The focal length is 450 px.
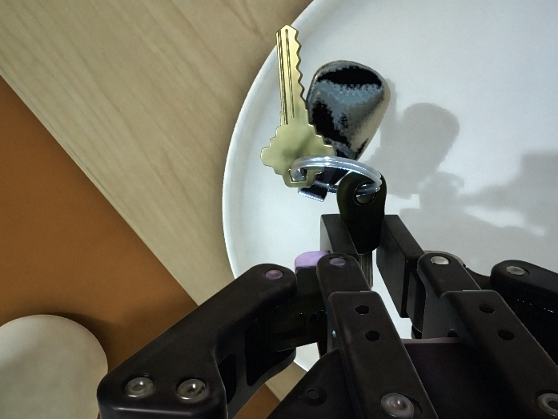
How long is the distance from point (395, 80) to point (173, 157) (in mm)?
117

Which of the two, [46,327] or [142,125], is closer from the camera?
[142,125]

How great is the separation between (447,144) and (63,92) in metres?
0.193

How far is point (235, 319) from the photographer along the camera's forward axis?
10.3 cm

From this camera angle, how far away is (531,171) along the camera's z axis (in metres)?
0.246

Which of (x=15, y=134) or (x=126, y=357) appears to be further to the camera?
(x=126, y=357)

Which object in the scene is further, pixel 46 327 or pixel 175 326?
pixel 46 327

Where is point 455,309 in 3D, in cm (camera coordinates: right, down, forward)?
(3.9, 2.2, 9.9)

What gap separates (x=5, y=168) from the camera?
26.2 cm

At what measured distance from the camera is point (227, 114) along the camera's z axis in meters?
0.224

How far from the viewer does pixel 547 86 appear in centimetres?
23.0

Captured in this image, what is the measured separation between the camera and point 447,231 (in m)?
0.255

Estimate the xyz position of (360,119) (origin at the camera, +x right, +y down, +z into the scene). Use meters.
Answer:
(0.027, -0.030, 0.151)

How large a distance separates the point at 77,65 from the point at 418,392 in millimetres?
202

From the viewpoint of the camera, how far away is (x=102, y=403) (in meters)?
0.081

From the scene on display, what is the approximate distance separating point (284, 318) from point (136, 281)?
0.203m

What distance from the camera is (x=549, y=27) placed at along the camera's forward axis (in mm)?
219
